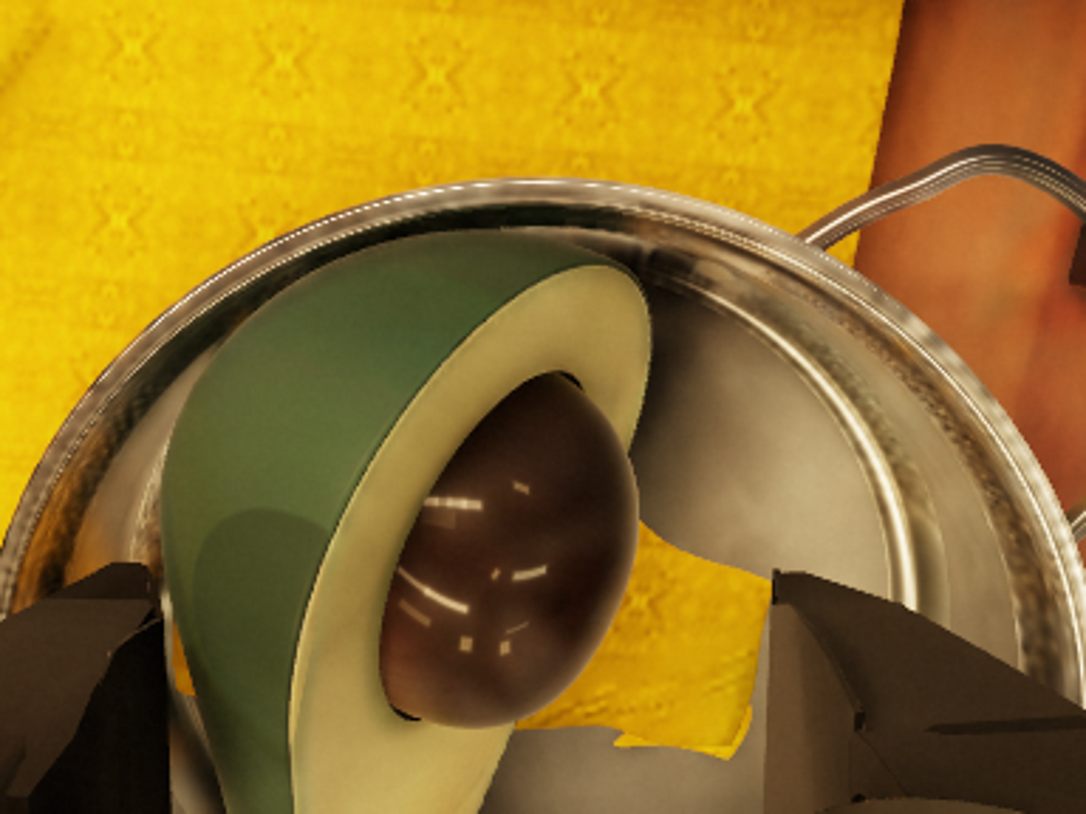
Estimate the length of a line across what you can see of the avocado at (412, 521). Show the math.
True span ~ 3.9 cm
Edges: (158, 521), (638, 521)
Apparent span = 638 - 158 = 480 px
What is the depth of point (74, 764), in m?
0.105
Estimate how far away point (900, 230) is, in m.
0.168
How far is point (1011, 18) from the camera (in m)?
0.163
